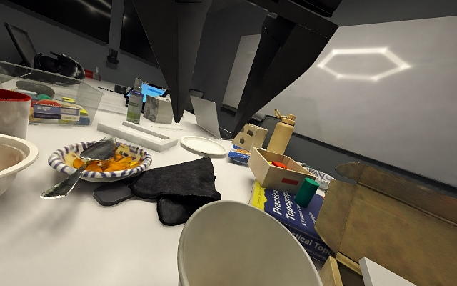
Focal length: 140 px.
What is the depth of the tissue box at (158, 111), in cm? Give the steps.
True size ≈ 12.8 cm
Endpoints: (156, 122), (161, 99)
Size in the image = √((161 - 156)² + (122 - 99)²) = 24 px
Distance from the camera = focal length × true size / size in the image = 140 × 12.8 / 24 = 74.7 cm
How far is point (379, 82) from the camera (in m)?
1.289
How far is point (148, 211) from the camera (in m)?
0.224
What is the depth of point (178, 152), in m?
0.477
